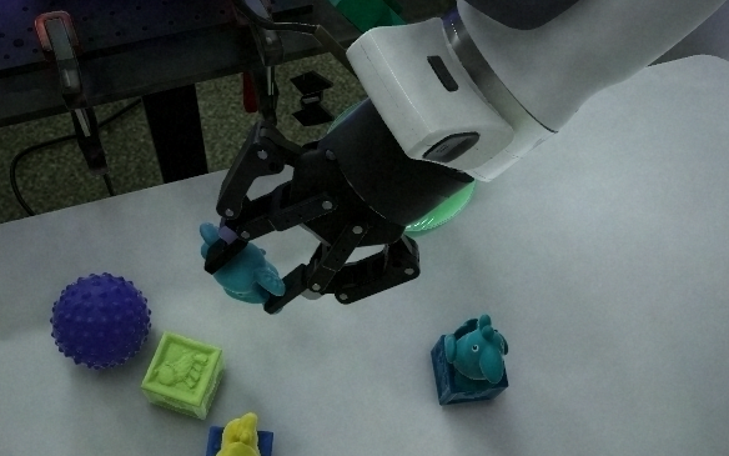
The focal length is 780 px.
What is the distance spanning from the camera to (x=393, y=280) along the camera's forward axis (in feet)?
1.636

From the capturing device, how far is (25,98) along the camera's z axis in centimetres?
71.4

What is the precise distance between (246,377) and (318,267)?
27.8 cm

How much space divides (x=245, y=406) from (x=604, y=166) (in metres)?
0.470

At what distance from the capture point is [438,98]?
365 millimetres

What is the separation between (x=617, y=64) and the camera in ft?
1.231

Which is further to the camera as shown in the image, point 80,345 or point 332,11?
point 332,11

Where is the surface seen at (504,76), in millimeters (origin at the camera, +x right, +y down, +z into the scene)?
(68, -73, 380)

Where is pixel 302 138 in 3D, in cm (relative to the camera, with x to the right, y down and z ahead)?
(-12.5, -18.1, 158.4)

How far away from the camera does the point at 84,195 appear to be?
147.7 cm

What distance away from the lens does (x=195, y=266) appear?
773mm

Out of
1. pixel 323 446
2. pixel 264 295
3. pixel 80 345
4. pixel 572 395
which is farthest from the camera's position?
pixel 572 395

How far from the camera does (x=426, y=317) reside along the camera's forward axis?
778mm

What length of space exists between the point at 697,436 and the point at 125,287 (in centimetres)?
55.5

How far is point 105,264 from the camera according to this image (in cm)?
76.4

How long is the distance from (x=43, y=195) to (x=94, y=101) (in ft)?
2.706

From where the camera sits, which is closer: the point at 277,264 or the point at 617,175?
the point at 277,264
